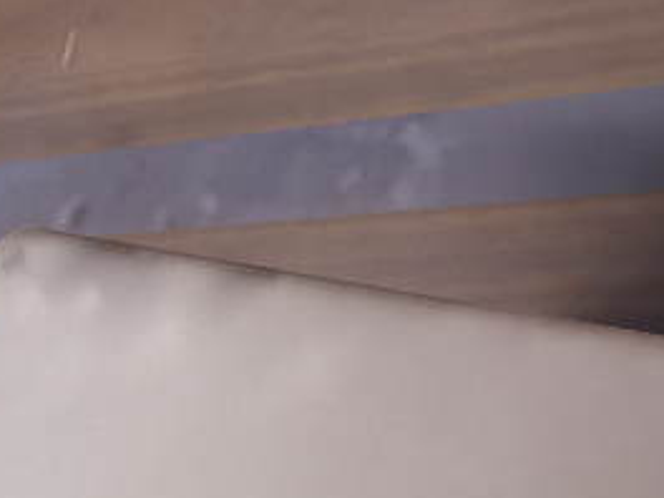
1. How far is the point at <290, 167> from me, looking through this camera (metres)? Just the number.
0.269
2. How much farther away does the point at <489, 164> sit than the point at <132, 481> (metres)? Just the number.
0.111
3. Where along the depth axis is the point at <257, 86>, counting from the camera (metres)? Just the number.
0.276
4. How much distance separates the camera from the point at <393, 96> (metres)? Just the number.
0.259
5. What depth does the camera see the point at <114, 303> at (metres)? Just the number.
0.140
